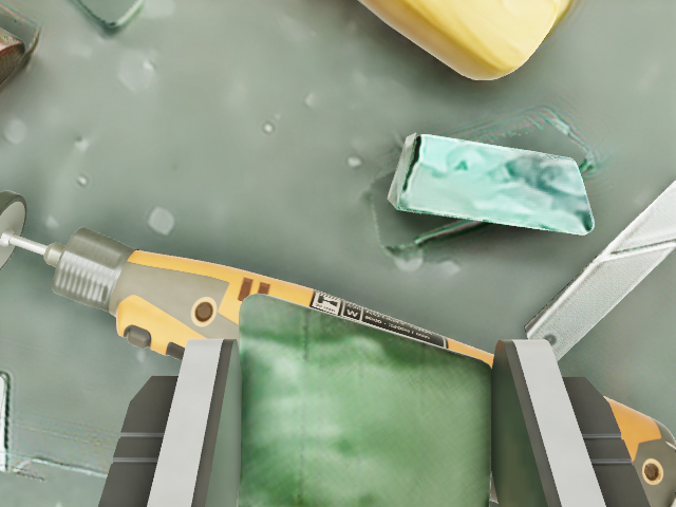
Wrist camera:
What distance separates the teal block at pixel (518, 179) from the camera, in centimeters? 23.6 centimeters
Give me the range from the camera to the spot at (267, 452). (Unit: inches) 4.5 inches
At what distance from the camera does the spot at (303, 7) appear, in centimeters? 26.0 centimeters
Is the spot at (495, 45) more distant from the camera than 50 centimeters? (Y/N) N
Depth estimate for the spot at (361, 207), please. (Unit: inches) 10.5 inches
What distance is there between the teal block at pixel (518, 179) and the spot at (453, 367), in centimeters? 13.3 centimeters
